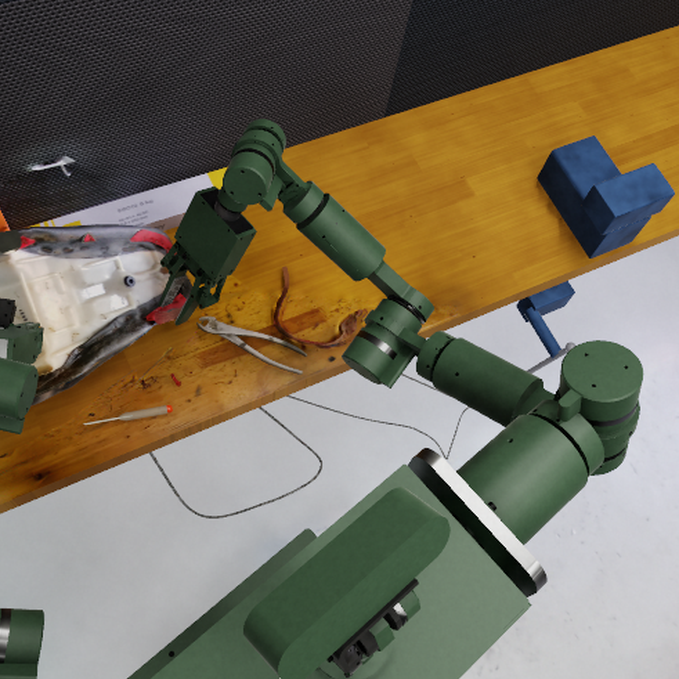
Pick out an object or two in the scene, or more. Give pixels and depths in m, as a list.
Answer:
- brown strap [347, 324]: 1.384 m
- silver pliers [227, 331]: 1.357 m

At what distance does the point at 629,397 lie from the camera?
88.1 cm

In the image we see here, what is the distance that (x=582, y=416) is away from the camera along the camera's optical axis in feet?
2.983

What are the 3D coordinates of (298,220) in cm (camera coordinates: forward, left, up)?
(108.3, 5.3, 15.3)

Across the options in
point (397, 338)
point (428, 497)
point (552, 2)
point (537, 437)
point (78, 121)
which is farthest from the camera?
point (552, 2)

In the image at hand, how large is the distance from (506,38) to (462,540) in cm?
110.1

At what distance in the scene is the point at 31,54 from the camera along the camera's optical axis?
110.5cm

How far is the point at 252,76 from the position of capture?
133.2cm

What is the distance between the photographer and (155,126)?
1330 mm

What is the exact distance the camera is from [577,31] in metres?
1.641

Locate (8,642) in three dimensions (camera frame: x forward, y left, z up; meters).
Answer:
(0.881, 0.351, -0.322)

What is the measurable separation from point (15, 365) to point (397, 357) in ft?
1.676

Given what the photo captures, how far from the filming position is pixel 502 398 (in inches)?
40.56

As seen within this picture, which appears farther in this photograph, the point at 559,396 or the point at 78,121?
the point at 78,121

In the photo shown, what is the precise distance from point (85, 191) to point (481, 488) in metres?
0.875

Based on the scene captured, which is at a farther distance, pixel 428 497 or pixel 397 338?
pixel 397 338

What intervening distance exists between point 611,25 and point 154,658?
1.598 m

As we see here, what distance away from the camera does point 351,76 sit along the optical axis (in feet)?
4.742
